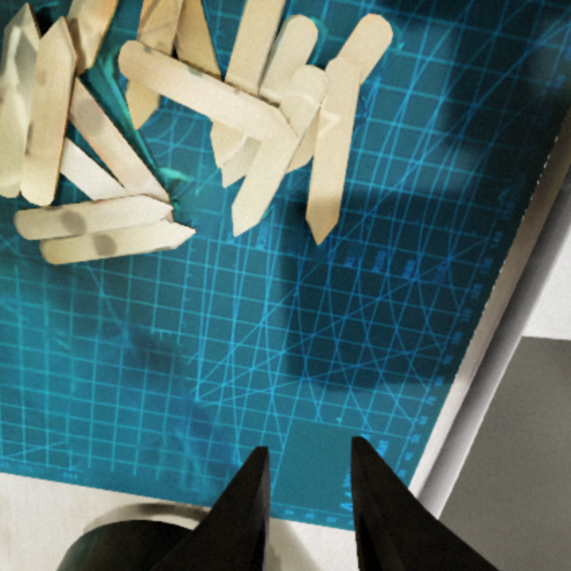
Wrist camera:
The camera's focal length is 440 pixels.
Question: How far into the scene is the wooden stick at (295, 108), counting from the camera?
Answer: ~13.2cm

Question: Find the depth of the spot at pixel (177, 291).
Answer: ~16.5cm

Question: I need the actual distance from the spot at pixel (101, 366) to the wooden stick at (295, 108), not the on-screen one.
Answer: ~12.7cm

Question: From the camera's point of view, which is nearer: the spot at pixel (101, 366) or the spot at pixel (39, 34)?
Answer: the spot at pixel (39, 34)

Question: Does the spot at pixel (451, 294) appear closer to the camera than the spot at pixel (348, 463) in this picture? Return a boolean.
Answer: true

